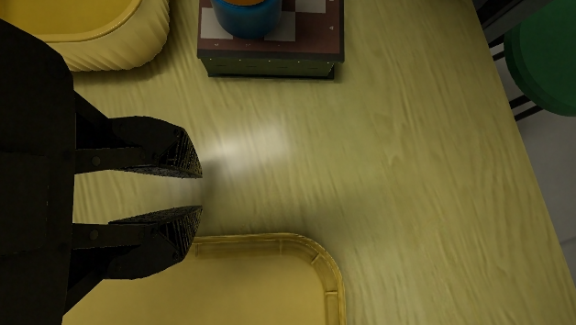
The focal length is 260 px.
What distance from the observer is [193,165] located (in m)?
0.171

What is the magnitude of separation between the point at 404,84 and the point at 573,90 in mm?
624

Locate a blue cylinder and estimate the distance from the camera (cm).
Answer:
[241,21], 18.5 cm

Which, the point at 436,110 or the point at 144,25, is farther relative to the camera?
the point at 436,110

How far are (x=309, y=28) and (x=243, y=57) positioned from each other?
0.195 feet

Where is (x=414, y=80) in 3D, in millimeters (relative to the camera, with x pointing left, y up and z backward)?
(-126, 82, -257)

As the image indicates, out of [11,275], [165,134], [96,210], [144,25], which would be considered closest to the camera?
[11,275]

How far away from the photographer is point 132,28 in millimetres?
197

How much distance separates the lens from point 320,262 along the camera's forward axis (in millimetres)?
233

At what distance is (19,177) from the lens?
55 mm

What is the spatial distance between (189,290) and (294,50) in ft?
0.717

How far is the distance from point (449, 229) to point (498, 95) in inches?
5.72

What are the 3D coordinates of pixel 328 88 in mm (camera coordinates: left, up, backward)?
(-40, 72, -250)

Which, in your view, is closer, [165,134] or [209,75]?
[165,134]

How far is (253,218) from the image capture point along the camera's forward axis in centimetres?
23.4

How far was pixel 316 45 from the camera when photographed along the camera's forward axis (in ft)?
0.695

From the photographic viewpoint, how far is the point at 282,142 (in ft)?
0.795

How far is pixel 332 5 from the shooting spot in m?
0.216
